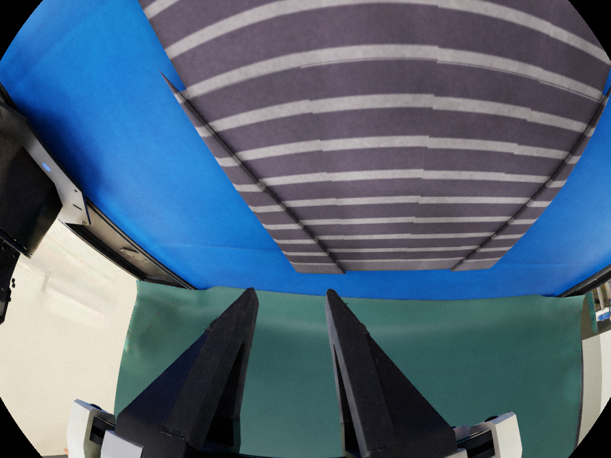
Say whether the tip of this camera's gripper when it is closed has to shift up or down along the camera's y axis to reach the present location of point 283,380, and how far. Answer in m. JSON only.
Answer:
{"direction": "down", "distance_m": 0.241}

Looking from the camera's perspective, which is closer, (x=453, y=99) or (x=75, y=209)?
(x=453, y=99)

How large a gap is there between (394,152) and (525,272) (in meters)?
0.335

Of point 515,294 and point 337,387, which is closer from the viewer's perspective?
point 337,387

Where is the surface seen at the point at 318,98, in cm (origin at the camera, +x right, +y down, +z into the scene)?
(0.6, -6.4, 10.5)

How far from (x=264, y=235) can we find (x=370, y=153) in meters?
0.143

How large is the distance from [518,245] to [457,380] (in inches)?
12.00

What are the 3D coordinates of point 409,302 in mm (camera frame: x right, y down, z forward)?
(183, 129, 384)

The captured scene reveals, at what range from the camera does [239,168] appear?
14.7cm

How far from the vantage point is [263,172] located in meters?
0.156

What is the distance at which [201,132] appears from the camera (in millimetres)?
125

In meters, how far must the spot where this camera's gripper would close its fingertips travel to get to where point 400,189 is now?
0.101

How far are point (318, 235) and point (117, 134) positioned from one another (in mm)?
192

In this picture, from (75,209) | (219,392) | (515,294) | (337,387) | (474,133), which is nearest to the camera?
(219,392)

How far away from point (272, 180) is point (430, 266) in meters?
0.204

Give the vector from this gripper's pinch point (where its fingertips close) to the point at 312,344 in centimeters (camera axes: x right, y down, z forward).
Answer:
(1.9, 17.9, 28.7)

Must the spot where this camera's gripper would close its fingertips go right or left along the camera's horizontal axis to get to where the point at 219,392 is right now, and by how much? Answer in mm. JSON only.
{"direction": "left", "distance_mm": 21}

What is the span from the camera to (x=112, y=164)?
0.161m

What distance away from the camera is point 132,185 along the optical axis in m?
0.187

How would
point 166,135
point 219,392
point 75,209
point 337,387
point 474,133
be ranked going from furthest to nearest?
1. point 75,209
2. point 166,135
3. point 474,133
4. point 337,387
5. point 219,392

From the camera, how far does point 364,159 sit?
136 mm

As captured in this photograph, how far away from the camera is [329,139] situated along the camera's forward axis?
127 millimetres

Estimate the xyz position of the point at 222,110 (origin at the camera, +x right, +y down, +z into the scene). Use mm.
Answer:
(-45, -65, 115)

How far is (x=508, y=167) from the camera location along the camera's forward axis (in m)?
0.115

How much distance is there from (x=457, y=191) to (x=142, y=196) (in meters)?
0.277

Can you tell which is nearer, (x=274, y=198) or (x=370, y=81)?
(x=370, y=81)

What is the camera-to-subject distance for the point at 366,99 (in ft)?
0.336
